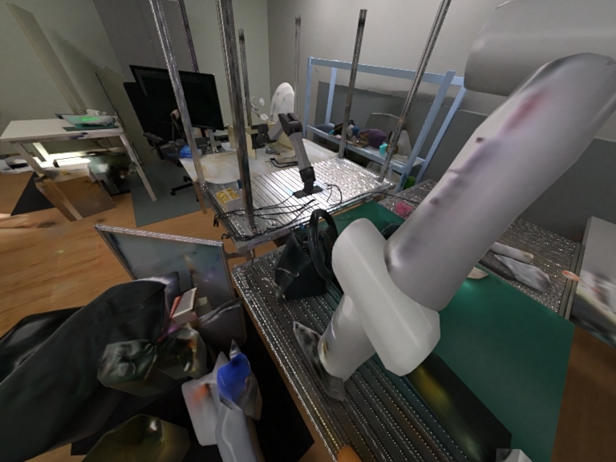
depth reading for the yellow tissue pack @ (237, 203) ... 1.004 m
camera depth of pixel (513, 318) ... 0.724 m
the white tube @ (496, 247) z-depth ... 0.979 m
